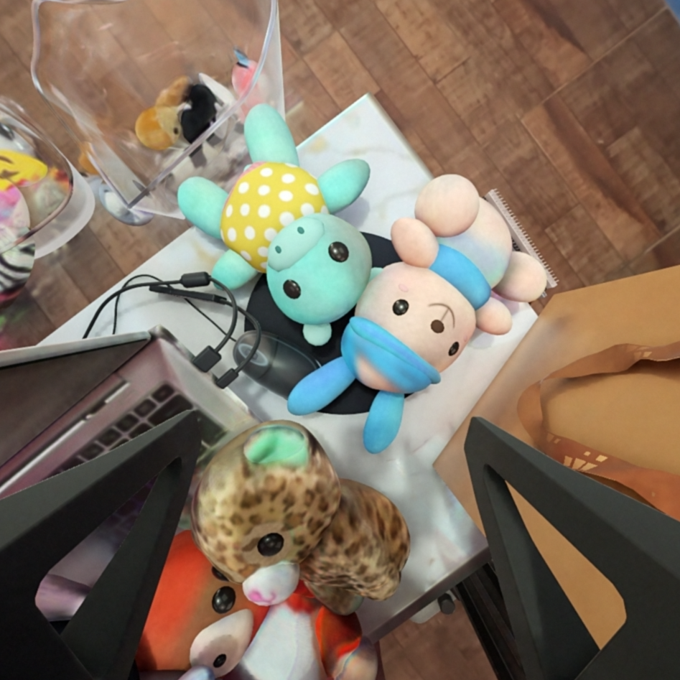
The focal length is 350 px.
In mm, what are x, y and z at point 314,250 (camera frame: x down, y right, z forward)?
(-64, -19, 252)

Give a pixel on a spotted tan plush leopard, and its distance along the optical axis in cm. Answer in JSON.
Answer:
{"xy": [353, 553], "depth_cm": 25.7}

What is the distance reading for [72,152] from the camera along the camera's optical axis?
1.112m

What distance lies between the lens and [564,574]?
15.9cm

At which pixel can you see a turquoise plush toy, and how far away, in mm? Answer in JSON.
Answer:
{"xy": [261, 217], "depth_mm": 283}

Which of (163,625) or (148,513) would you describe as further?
(163,625)

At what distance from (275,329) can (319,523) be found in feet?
0.623

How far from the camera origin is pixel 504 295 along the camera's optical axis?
307 mm

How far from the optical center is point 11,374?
0.423ft

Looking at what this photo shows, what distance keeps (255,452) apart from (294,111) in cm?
120.2

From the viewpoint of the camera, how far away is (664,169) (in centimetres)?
112.8

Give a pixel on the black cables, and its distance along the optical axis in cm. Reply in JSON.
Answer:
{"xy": [209, 356], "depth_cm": 25.0}

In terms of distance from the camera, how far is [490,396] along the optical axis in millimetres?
335

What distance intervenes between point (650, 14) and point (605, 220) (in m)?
0.655

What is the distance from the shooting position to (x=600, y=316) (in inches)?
10.16

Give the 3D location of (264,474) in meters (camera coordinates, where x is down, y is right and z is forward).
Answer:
(0.088, -0.050, 0.226)

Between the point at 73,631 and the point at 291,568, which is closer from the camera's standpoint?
the point at 73,631

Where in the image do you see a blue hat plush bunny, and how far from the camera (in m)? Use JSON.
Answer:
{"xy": [470, 254], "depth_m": 0.270}

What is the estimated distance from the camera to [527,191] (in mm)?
1124

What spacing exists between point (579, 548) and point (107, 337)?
8.31 inches

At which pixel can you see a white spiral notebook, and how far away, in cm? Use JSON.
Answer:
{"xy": [492, 194], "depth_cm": 84.4}
